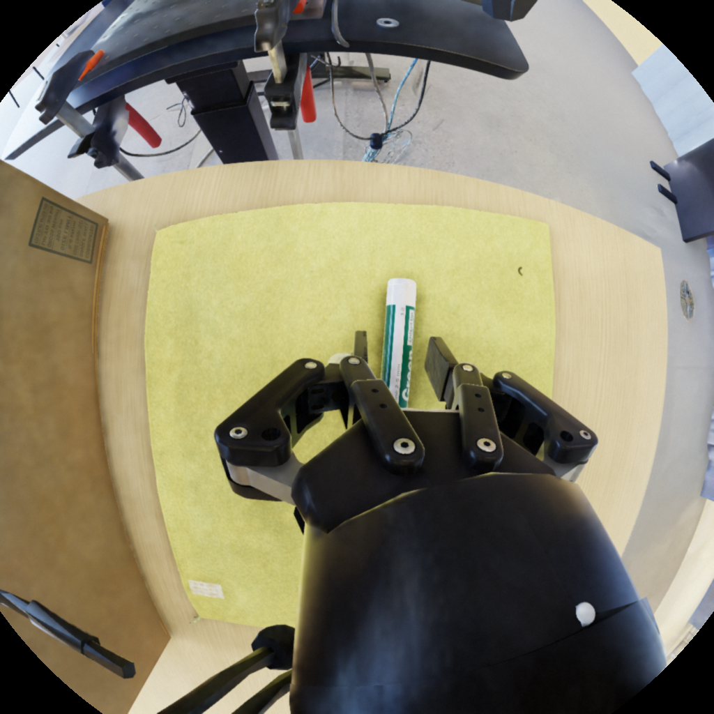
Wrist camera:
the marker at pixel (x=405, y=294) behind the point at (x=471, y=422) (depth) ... 8.7 cm
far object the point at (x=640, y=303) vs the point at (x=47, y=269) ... the point at (x=640, y=303)
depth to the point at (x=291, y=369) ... 11.9 cm
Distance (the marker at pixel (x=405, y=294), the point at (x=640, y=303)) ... 25.9 cm
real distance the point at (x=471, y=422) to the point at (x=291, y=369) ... 7.1 cm
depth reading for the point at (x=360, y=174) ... 19.6 cm
